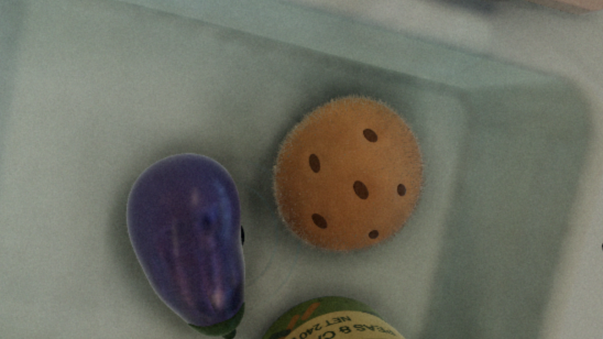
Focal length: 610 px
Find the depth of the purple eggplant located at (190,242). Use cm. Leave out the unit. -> 19.0
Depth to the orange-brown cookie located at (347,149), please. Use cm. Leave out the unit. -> 20.9
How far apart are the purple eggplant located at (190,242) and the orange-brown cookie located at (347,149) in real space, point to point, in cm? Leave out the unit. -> 6.2
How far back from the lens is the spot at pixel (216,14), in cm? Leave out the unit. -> 19.9
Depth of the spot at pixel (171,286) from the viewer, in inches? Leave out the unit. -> 7.8
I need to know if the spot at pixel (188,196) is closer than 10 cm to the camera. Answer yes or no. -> No
